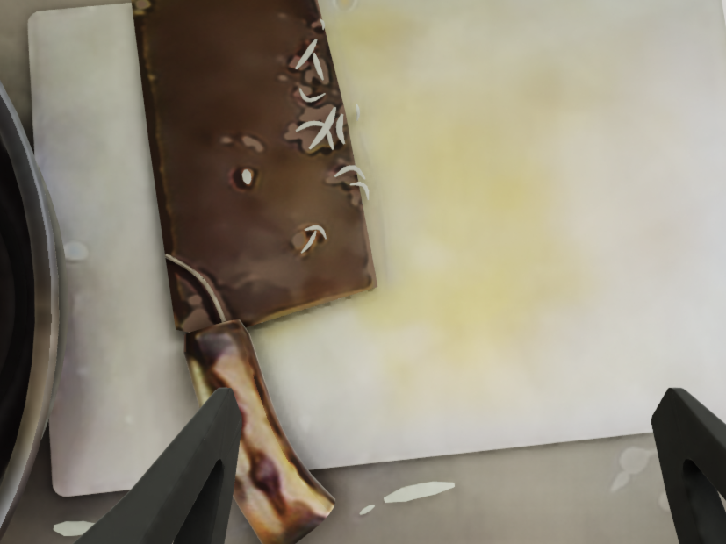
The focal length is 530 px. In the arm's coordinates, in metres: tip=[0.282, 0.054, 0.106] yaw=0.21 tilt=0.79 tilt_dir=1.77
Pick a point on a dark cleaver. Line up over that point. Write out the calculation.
Dark cleaver: at (226, 96)
Spot straight below the gripper: (415, 340)
Offset right in the picture: about -0.109 m
Offset up in the picture: about 0.139 m
Picture right, in the arm's axes = (cos(yaw), sin(yaw)) = (cos(0.21), sin(0.21)) = (0.978, 0.208)
Picture up, in the arm's axes = (-sin(yaw), cos(yaw)) = (-0.208, 0.978)
Move = offset right * picture right + offset up * picture up = -0.109 * (0.978, 0.208) + 0.139 * (-0.208, 0.978) = (-0.136, 0.113) m
New position = tip + move = (0.282, 0.054) + (-0.136, 0.113) = (0.146, 0.167) m
Length of the move = sqrt((-0.136)^2 + 0.113^2) = 0.177 m
Lined up to begin with (within 0.02 m)? 0.177 >= 0.02, so no
